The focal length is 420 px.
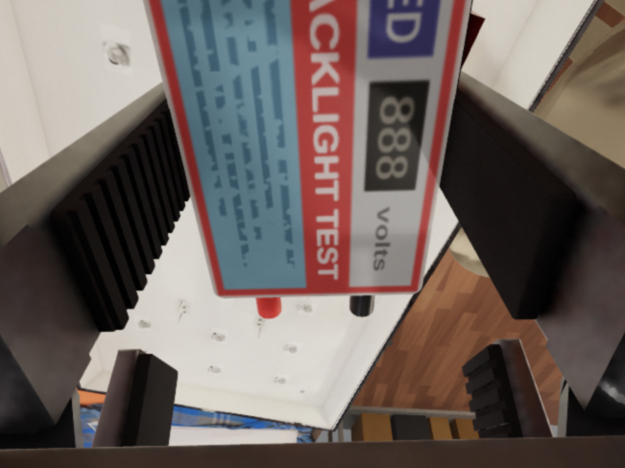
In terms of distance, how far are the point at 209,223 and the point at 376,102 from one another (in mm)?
47

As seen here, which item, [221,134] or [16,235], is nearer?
[16,235]

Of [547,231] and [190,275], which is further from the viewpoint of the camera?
[190,275]

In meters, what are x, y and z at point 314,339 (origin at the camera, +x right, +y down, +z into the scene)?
(0.003, 0.176, 0.712)

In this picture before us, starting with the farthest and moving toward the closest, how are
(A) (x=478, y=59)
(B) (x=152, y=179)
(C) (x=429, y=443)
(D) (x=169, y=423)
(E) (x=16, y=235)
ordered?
(A) (x=478, y=59), (D) (x=169, y=423), (B) (x=152, y=179), (E) (x=16, y=235), (C) (x=429, y=443)

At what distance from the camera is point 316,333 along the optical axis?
70.0cm

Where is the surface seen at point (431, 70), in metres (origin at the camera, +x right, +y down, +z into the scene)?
(0.022, -0.030, 0.077)

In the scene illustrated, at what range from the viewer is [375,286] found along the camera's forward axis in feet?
0.37

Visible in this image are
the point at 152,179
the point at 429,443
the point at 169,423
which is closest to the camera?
the point at 429,443

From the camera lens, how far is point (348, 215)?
9.8cm

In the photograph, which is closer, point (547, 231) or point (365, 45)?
point (547, 231)

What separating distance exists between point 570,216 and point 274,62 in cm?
5.5

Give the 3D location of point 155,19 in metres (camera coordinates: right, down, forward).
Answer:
(-0.027, -0.037, 0.072)

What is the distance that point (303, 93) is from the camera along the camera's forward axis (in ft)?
0.26

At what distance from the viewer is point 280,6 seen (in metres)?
0.07

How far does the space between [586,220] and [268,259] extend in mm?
73

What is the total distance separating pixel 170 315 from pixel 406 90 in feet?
2.20

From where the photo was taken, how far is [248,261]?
0.349 feet

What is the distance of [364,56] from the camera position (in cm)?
7.6

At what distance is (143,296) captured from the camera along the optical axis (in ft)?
2.14

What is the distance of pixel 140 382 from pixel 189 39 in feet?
0.23

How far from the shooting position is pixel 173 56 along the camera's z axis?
7.6cm
